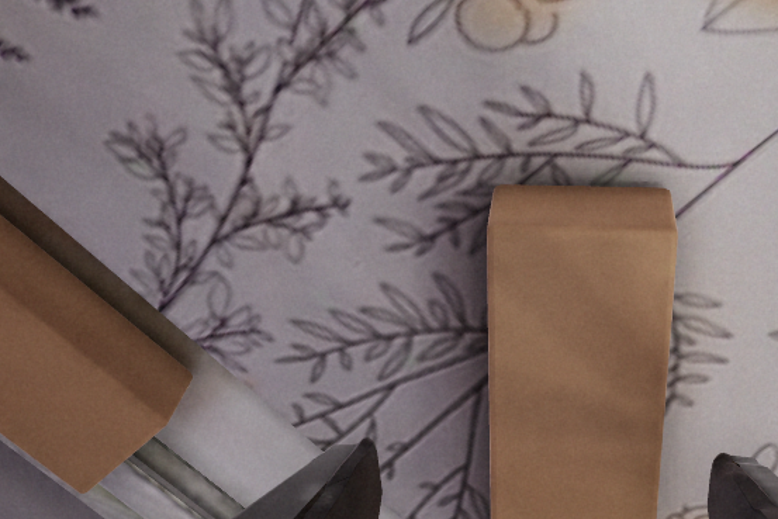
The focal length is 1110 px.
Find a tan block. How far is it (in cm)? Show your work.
Position in the image: (580, 251)
Edges: (488, 371), (668, 371)
Size in pixels = 668 - 488 = 180 px
Real size ~ 2.5 cm
Distance from the camera = focal length * real size / size in pixels = 1110 * 2.5 / 180 = 15.4 cm
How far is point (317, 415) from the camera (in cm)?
18.2
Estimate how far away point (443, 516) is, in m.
0.19
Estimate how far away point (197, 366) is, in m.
0.20
